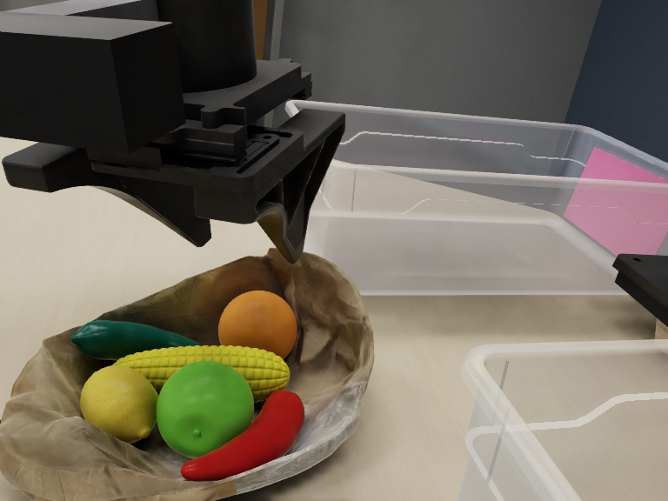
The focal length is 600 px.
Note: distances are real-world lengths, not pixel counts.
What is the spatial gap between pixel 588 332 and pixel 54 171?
0.386 metres

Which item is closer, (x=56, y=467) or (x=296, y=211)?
(x=56, y=467)

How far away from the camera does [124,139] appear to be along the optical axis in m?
0.136

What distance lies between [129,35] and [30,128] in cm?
3.5

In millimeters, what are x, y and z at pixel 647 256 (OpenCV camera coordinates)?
(246, 4, 473)

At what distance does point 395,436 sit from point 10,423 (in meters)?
0.185

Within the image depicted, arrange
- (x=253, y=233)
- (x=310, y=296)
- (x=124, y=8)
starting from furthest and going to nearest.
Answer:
(x=253, y=233)
(x=310, y=296)
(x=124, y=8)

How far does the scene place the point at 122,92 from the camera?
0.132 meters

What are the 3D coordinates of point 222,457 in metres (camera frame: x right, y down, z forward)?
(-0.046, 0.085, 0.247)

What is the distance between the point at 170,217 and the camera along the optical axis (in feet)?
0.953

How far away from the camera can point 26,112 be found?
14.1 cm

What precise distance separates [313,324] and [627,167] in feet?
1.197

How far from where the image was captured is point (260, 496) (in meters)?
0.276

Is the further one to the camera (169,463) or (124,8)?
(169,463)

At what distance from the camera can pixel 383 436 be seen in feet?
1.057

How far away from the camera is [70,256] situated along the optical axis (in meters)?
0.447

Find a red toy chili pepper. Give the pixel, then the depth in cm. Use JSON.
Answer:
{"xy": [263, 444], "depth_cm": 26.4}

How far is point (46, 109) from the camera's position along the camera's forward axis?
0.456 feet
